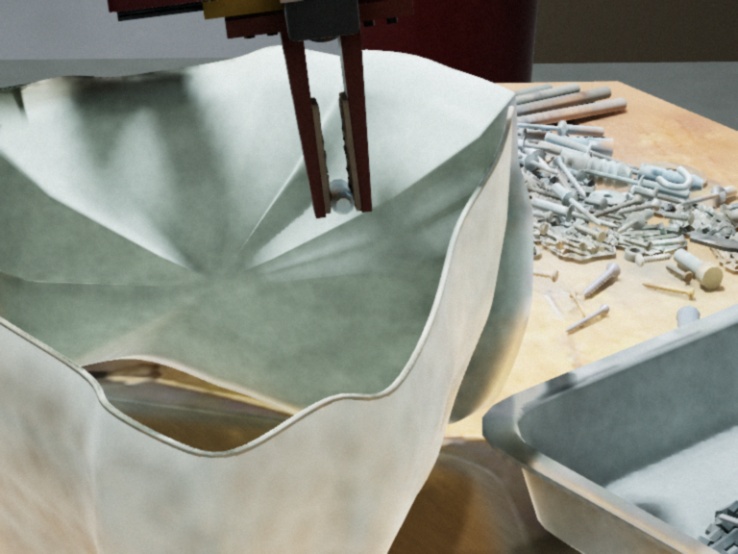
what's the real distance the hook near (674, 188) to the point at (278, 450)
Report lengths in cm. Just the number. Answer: 51
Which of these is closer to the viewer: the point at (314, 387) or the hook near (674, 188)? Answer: point at (314, 387)
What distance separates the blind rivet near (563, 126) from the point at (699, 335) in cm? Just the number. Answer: 30
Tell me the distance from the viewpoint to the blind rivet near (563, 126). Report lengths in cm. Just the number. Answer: 124
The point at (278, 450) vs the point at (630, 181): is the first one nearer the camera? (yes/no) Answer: Yes.
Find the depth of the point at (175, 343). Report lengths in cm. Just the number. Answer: 95
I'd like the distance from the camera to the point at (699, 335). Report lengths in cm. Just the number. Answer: 96
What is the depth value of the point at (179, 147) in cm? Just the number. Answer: 92
